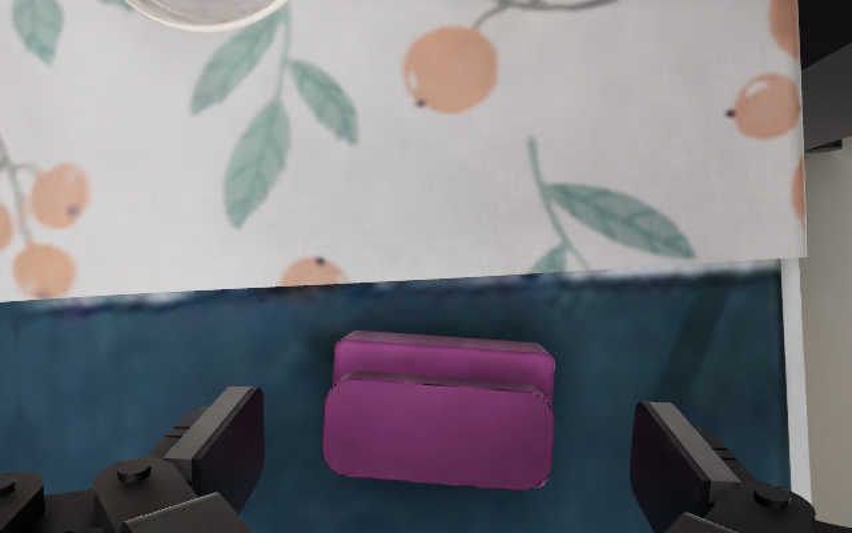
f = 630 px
end effector lateral offset to the purple toy brick near x=404, y=435: left 1 cm
in-plane offset from the tool axis to the point at x=430, y=529: left 0 cm and down 5 cm
finger alignment to the point at x=827, y=5: right 21 cm and up 14 cm
gripper translation to the point at x=549, y=193: right 3 cm, up 5 cm and forward 5 cm
fingers to the point at x=827, y=5 forward along the approach axis: 24 cm
